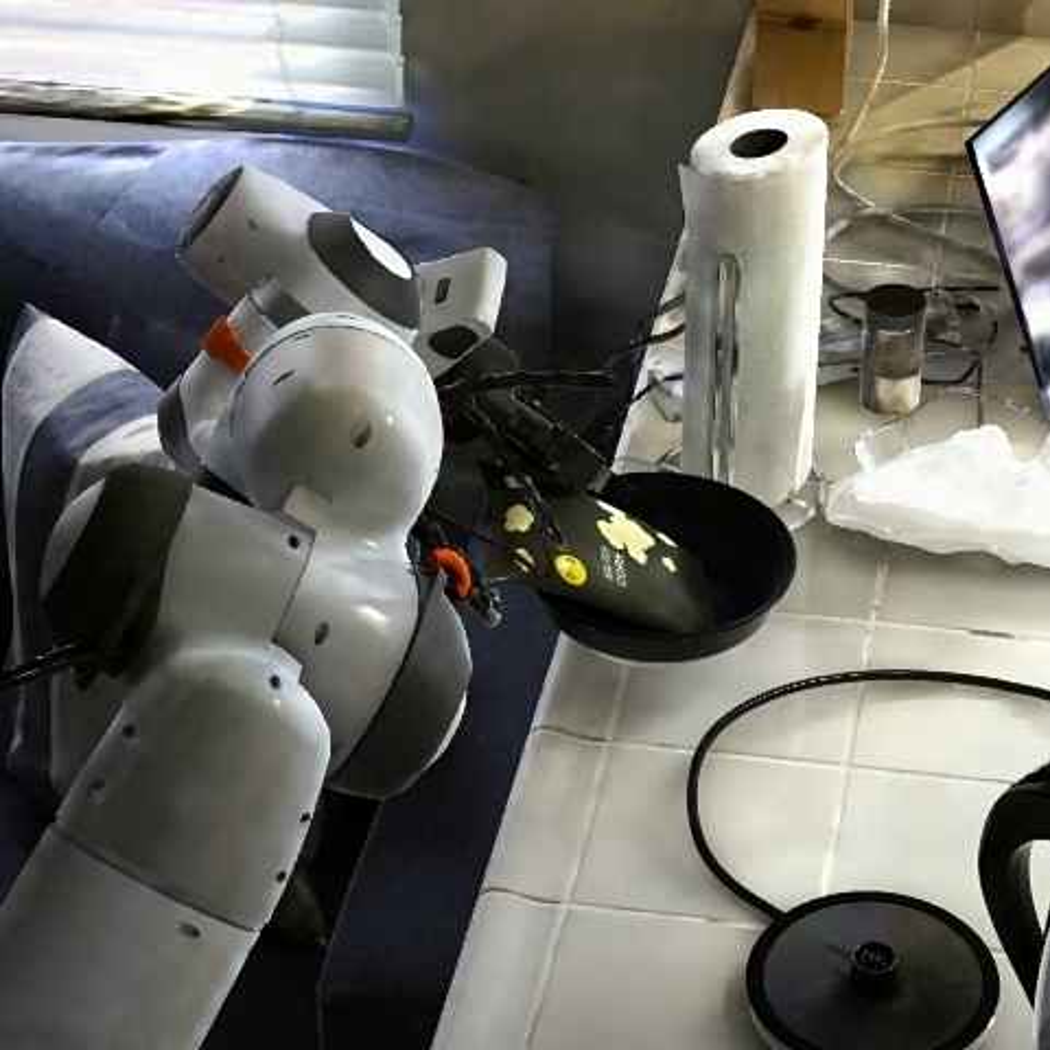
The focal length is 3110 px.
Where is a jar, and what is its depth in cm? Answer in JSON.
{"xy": [889, 337], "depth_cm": 228.7}
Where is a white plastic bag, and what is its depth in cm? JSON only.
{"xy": [1020, 510], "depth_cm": 216.5}
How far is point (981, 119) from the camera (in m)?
2.70
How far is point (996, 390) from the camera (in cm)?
236.5
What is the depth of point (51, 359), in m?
2.60
